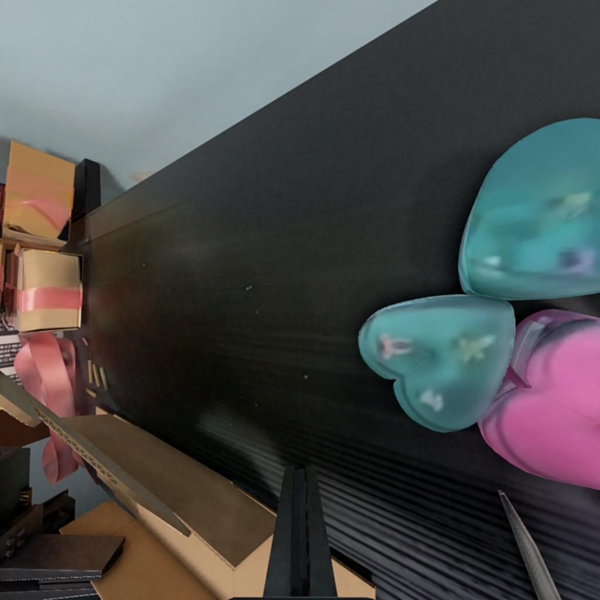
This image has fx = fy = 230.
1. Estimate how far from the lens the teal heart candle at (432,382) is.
2.7 inches
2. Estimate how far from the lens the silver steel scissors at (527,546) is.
2.8 inches
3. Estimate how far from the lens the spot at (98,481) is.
10.7 inches
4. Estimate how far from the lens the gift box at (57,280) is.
9.9 inches
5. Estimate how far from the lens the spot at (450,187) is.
3.3 inches
